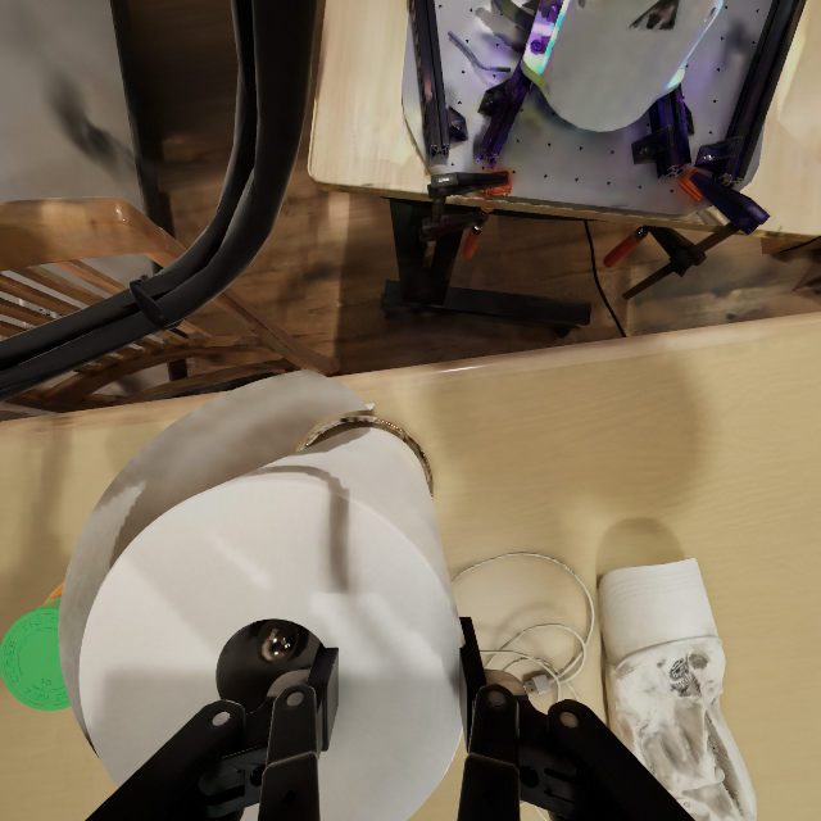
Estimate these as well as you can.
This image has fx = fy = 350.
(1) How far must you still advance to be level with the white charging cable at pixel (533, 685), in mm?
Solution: 251 millimetres more.
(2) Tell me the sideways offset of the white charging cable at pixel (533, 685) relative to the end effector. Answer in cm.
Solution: My estimate is 14.5 centimetres to the right.
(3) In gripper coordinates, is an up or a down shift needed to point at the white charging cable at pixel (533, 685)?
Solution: You'd move down.
